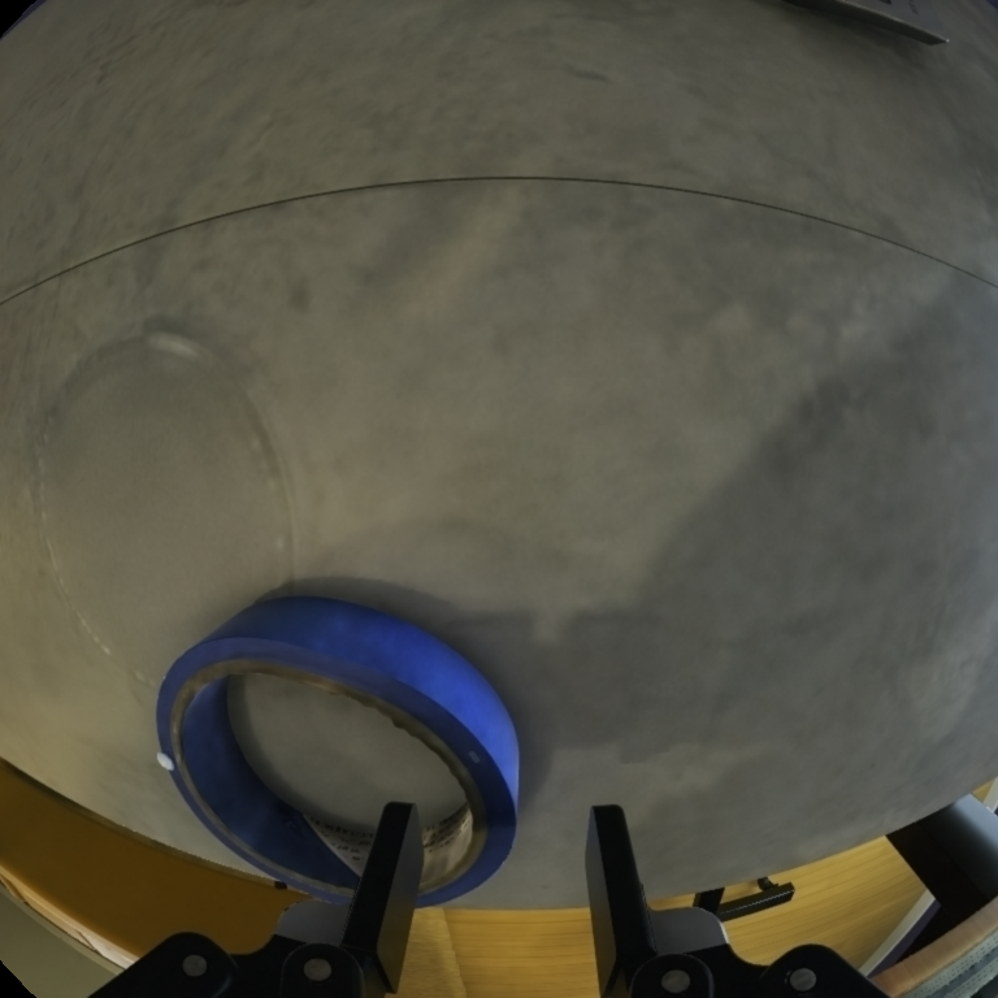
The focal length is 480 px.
### Estimate how far the blue masking tape located at x=189, y=732 sits to the left or right of the gripper tips. [cm]
8.0 centimetres left

### Checking: how far is the blue masking tape located at x=189, y=732 from my camera right now, in cm?
9.1 centimetres

### Current distance from fingertips to point x=264, y=805, in cm?
8.1 centimetres

### Could you tell me the side and height adjustment to line the gripper up with point x=330, y=372, in cm?
3.8 centimetres left, then 9.7 centimetres up

### For alignment with point x=671, y=212, how should the TCP move sideways and vertically in the tool frame, in cm?
3.8 centimetres right, then 13.5 centimetres up

### How much should the hand move up or down, in its own frame, to line up with the blue masking tape located at x=189, y=732, in cm?
1.2 centimetres up

